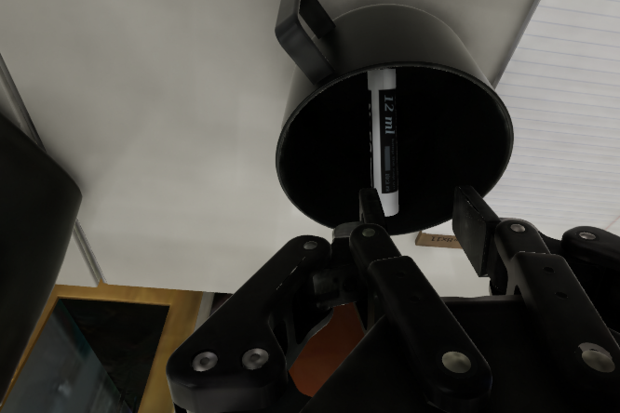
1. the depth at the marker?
0.229 m
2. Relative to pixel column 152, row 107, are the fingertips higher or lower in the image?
lower
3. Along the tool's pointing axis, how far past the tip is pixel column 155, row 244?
0.197 m
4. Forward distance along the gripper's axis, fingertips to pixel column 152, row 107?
0.130 m
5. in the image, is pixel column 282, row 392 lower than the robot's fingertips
yes
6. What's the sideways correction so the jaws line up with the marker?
0.010 m left
